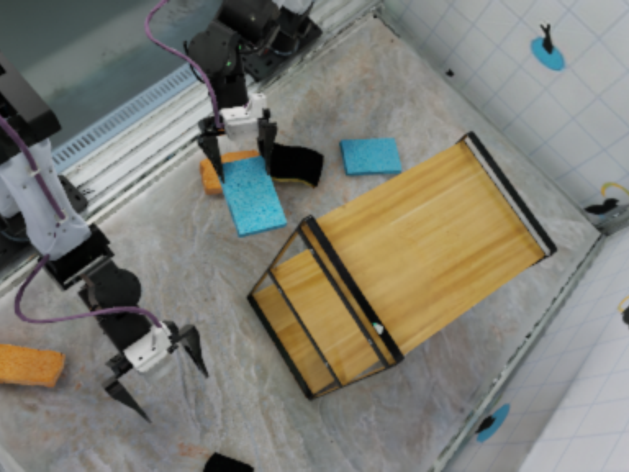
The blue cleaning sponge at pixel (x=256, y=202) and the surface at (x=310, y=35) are 51.5 cm apart.
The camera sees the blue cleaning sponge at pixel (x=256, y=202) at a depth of 92.8 cm.
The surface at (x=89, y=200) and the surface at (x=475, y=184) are 64.4 cm apart.
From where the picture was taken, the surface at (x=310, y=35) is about 127.7 cm away.
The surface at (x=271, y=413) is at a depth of 100.1 cm.
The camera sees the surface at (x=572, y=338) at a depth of 109.4 cm.
